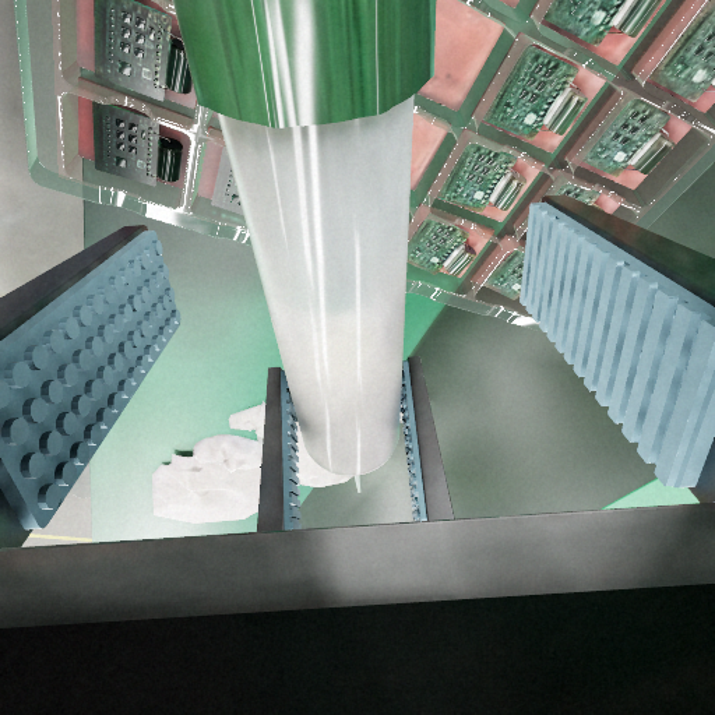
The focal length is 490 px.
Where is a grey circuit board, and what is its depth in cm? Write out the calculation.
Position in the image: (129, 154)
Endpoints: (93, 134), (181, 159)
Apparent size = √((181 - 93)² + (159 - 134)²) = 91 px
Physical size ≈ 6.1 cm
Distance = focal length × physical size / apparent size = 490 × 6.1 / 91 = 32.8 cm
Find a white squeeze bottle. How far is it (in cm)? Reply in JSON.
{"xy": [333, 210], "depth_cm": 10.7}
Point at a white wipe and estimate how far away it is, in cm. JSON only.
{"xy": [212, 447], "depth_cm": 67.5}
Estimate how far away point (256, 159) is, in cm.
10.1
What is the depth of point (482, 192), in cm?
39.3
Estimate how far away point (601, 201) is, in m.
0.413
